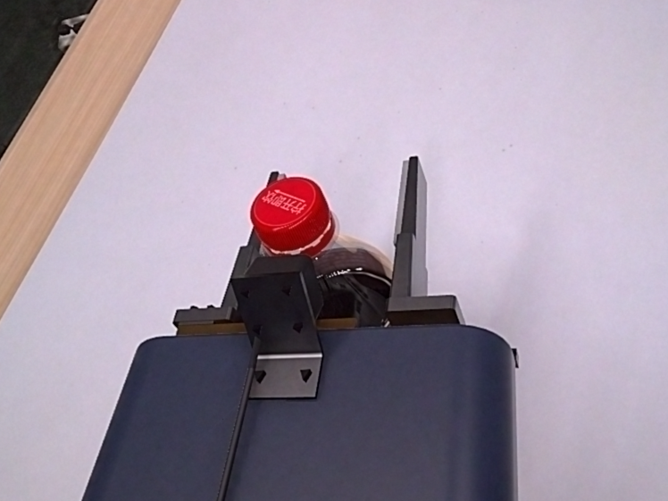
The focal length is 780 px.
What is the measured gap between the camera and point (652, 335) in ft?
1.293

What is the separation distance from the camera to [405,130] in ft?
1.591

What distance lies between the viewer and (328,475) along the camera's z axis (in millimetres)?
262

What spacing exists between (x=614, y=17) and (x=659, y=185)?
11.7 centimetres

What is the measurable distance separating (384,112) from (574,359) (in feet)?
0.639

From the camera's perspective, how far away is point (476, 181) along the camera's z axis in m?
0.457

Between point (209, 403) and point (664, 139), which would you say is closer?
point (209, 403)

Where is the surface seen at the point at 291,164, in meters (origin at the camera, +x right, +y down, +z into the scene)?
(-0.027, -0.055, 0.501)

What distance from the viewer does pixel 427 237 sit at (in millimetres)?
453

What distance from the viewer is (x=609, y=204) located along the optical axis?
0.426 m

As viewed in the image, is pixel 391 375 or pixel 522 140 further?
pixel 522 140

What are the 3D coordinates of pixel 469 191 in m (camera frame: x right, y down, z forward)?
(0.079, -0.035, 0.456)

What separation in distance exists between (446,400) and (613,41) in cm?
29.6

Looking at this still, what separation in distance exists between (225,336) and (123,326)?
203mm

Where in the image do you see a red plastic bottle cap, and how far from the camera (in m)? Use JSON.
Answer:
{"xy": [297, 217], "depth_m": 0.291}

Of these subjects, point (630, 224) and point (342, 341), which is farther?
point (630, 224)

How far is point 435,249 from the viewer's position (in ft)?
1.471

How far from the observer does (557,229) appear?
43.0 centimetres
